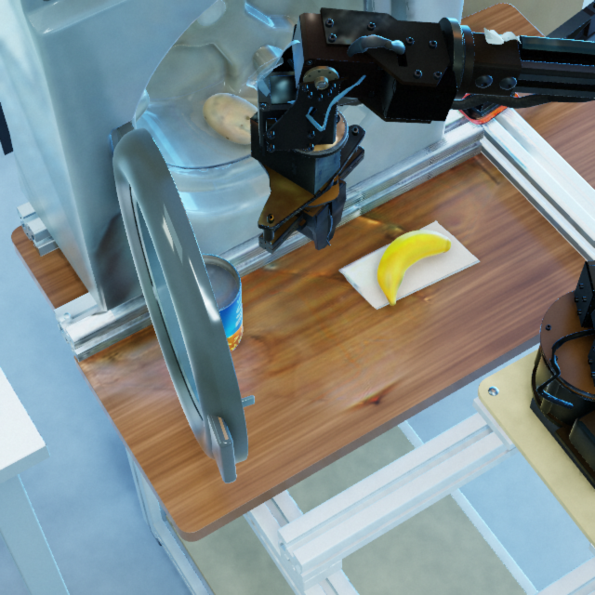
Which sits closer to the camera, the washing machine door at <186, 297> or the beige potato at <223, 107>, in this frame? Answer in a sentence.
In the depth comparison of the washing machine door at <186, 297> and the beige potato at <223, 107>, the closer one is the washing machine door.
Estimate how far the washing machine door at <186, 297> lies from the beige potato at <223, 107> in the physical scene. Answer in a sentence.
The distance separating the beige potato at <223, 107> and the washing machine door at <186, 297> is roughly 377 millimetres.
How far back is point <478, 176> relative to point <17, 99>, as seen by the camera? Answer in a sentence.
Relative to the camera, point <478, 176> is deeper than point <17, 99> by 254 millimetres.
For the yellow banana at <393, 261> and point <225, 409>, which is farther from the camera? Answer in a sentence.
Between point <225, 409> and the yellow banana at <393, 261>, the one that lies farther from the camera is the yellow banana at <393, 261>.
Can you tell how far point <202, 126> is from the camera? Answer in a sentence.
As far as I can tell, point <202, 126> is 1219 millimetres from the camera.
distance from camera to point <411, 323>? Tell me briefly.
In camera coordinates, point <411, 323> has a depth of 1224 millimetres.
